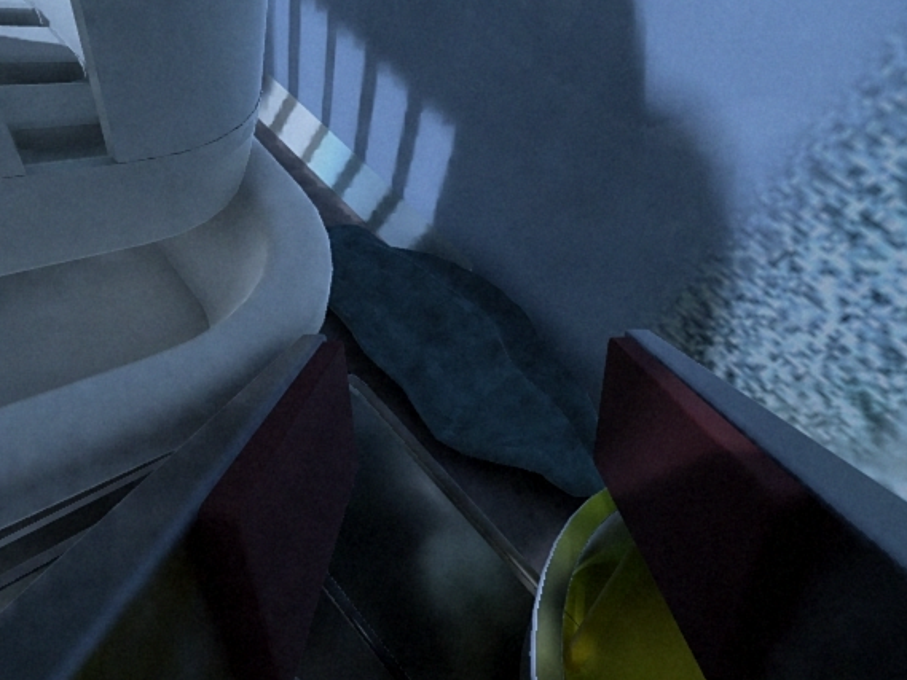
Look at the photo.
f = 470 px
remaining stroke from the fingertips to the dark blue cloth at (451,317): 7.1 centimeters
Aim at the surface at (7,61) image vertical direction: up
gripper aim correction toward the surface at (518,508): right 1.4 centimeters, down 4.9 centimeters
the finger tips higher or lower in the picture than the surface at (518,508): higher
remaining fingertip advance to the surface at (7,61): 3.5 centimeters
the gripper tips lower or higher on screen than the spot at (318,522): higher
